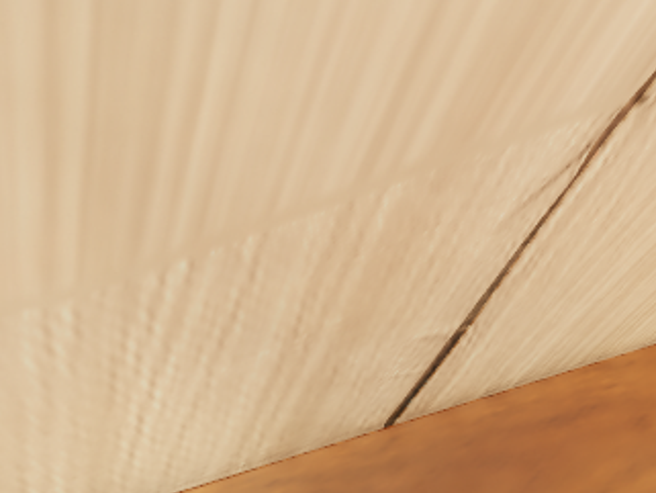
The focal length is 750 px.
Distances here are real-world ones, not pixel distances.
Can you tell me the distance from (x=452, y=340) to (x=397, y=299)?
0.042m

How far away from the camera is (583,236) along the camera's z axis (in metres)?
0.201

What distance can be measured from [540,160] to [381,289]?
0.049 m

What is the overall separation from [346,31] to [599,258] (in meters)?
0.128

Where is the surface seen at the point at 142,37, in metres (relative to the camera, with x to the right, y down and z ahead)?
(-0.026, -0.029, 0.108)

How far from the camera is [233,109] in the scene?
0.124 m

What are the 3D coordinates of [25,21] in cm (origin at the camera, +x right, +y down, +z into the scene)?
(-3.9, -2.9, 10.0)

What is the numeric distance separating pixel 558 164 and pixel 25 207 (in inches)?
4.42

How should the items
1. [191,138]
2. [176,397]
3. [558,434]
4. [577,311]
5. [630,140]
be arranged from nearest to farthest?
1. [191,138]
2. [630,140]
3. [176,397]
4. [577,311]
5. [558,434]

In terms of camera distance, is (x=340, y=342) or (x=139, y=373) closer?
(x=139, y=373)

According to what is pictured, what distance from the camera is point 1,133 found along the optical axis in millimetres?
112

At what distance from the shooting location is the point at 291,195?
14.6 centimetres

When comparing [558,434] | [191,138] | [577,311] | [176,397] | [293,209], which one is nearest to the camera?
[191,138]

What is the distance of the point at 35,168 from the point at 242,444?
13.6cm

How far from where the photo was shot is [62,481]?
207mm

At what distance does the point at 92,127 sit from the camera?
0.384 ft

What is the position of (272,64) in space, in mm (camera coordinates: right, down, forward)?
(-9, -28, 120)

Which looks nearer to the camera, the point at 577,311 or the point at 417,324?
the point at 417,324

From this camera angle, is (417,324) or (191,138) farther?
(417,324)

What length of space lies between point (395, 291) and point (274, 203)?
55mm

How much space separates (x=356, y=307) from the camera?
0.189 meters

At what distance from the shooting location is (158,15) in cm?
10.6

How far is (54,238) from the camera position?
13.2 cm
